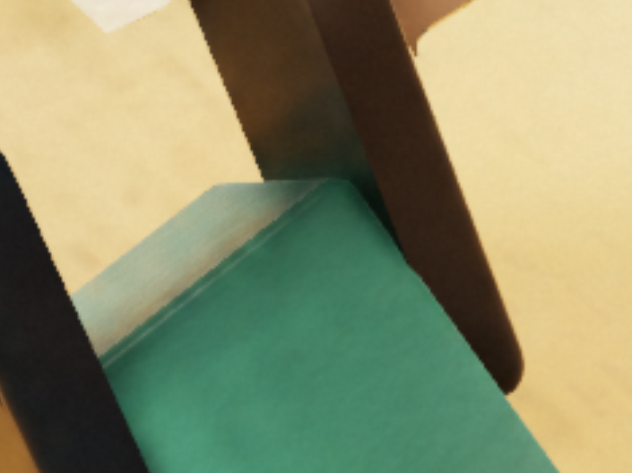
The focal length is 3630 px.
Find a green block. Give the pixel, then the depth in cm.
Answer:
(267, 356), 24.7 cm

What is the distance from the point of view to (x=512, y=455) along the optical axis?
0.252m

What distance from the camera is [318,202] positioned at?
9.76 inches

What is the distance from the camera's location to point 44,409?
0.786ft

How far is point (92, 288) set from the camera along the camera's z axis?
0.271m

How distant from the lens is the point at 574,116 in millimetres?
550

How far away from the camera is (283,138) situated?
0.259m

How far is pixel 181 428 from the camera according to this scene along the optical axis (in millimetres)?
245

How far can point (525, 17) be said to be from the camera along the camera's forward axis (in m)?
0.585
